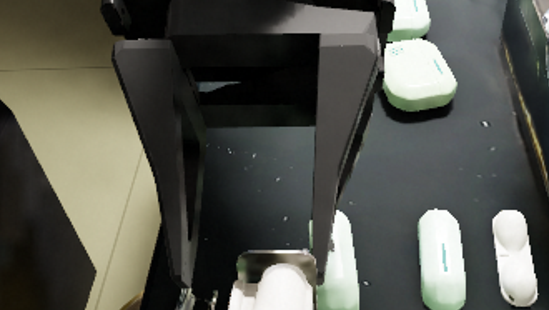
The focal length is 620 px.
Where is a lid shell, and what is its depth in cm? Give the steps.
Location: (440, 230)
Edge pixels: (421, 262), (462, 260)
Size in pixels = √((462 - 421)² + (262 - 260)²) = 41 px
Physical size ≈ 2.0 cm
Depth = focal length × physical size / size in pixels = 620 × 2.0 / 41 = 30.2 cm
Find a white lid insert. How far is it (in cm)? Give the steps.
Location: (516, 264)
Edge pixels: (507, 210), (521, 306)
Size in pixels = √((521 - 507)² + (306 - 210)²) = 97 px
Physical size ≈ 5.0 cm
Depth = focal length × physical size / size in pixels = 620 × 5.0 / 97 = 32.0 cm
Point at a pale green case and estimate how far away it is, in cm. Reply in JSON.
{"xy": [426, 69], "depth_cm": 39.2}
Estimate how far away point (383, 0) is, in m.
0.211
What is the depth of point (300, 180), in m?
0.356
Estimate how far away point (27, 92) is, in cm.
85.4
